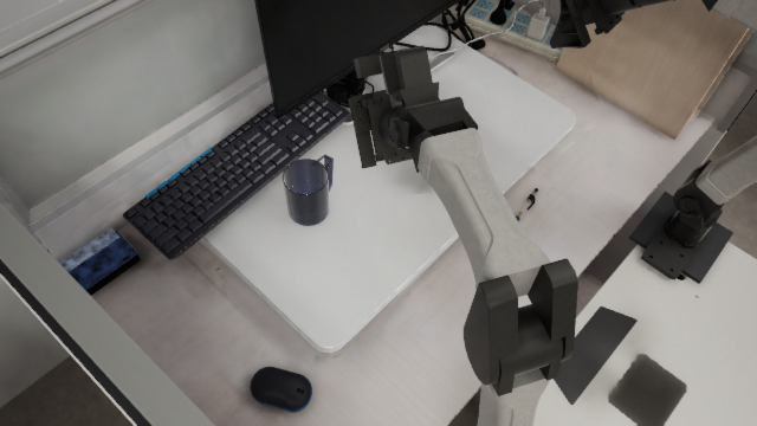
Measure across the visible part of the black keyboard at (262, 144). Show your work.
True size ≈ 43.1 cm
Opposite edges: (146, 238), (326, 94)
Apparent size = √((326 - 146)² + (238 - 94)²) = 231 px
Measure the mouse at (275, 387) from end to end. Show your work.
True size ≈ 9.5 cm
Opposite edges: (250, 381), (311, 397)
Apparent size = √((311 - 250)² + (397 - 381)²) = 63 px
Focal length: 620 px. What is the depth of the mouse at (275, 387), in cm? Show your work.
Distance from the camera = focal length × true size / apparent size = 620 × 9.5 / 63 = 93.5 cm
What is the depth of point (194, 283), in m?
1.054
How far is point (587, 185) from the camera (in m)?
1.209
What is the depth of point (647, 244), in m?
1.119
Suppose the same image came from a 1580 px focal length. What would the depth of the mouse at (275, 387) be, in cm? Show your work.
Distance from the camera = focal length × true size / apparent size = 1580 × 9.5 / 63 = 238.3 cm
